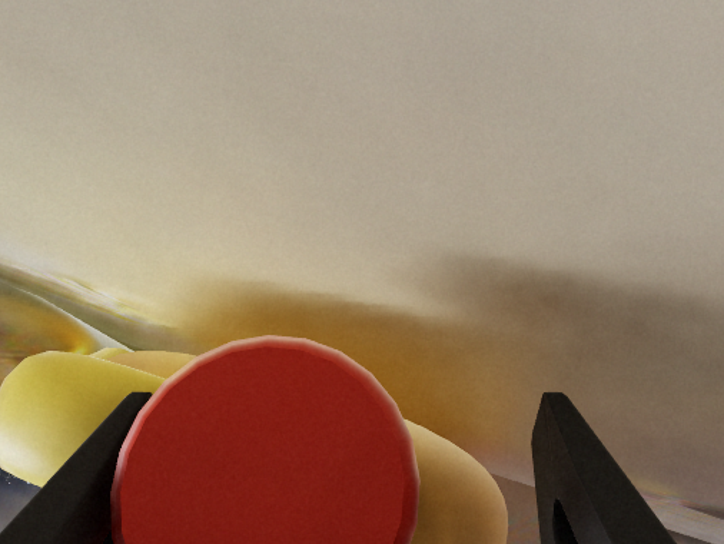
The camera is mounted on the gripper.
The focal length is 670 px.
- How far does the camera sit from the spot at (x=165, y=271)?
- The camera is 151 mm from the spot at (x=165, y=271).
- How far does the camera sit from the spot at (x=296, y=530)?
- The camera is 80 mm from the spot at (x=296, y=530).
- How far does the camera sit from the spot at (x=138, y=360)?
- The camera is 222 mm from the spot at (x=138, y=360).
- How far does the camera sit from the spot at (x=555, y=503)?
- The camera is 97 mm from the spot at (x=555, y=503).
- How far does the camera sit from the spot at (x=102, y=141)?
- The camera is 88 mm from the spot at (x=102, y=141).
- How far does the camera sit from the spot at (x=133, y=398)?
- The camera is 101 mm from the spot at (x=133, y=398).
